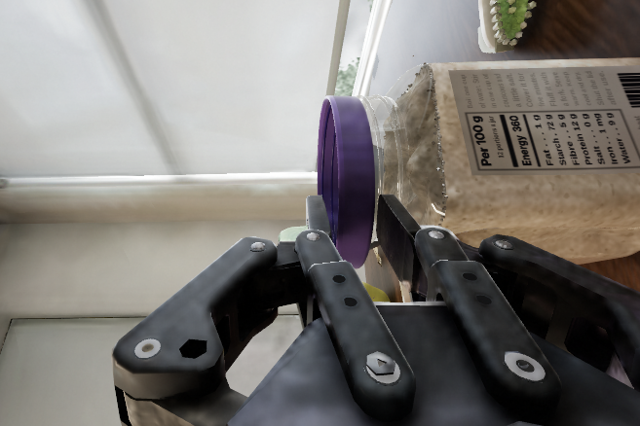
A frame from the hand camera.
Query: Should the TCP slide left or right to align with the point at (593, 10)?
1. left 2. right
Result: 2
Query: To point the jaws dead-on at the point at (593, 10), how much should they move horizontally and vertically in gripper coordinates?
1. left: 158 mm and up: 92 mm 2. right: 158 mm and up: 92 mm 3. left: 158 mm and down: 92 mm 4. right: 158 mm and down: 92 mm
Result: 2
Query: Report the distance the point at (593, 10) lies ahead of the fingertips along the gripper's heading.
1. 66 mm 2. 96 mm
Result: 2
